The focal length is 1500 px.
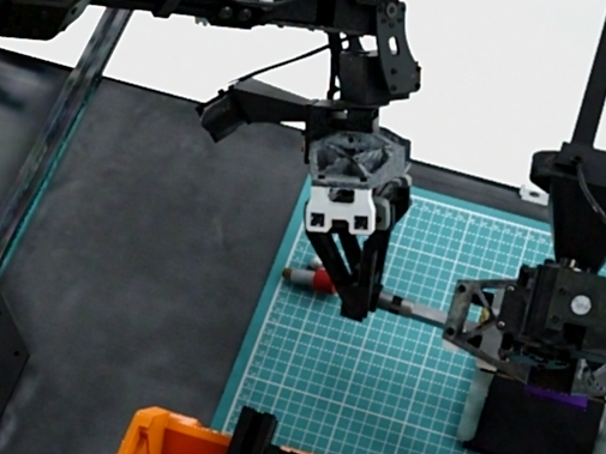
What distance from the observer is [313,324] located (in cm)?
119.5

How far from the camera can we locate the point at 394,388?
3.826 ft

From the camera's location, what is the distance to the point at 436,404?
115.9 centimetres

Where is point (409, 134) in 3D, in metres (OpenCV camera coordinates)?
(0.156, -0.135, 2.185)

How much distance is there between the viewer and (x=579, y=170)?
3.017ft

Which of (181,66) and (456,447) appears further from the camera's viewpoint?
(181,66)

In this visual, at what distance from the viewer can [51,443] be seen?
1144mm

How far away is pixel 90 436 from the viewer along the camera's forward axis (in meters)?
1.147

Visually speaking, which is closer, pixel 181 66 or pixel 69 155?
pixel 69 155

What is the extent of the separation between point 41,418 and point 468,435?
0.326 metres

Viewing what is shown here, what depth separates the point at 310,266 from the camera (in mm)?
1206

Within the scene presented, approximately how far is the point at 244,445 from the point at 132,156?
482 mm

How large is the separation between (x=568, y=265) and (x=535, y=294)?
2.7 cm

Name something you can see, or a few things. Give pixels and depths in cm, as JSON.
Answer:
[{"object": "black aluminium profile", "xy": [256, 439], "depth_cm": 84.5}, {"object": "red cylinder", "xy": [322, 282], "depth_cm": 119.4}]

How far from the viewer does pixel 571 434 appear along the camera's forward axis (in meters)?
1.136

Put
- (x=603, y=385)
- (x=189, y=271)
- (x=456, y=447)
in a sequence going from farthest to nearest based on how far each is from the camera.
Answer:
1. (x=189, y=271)
2. (x=456, y=447)
3. (x=603, y=385)

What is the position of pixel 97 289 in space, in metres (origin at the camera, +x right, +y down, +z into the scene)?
(-0.166, 0.050, 1.213)

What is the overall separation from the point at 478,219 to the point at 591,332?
427 mm
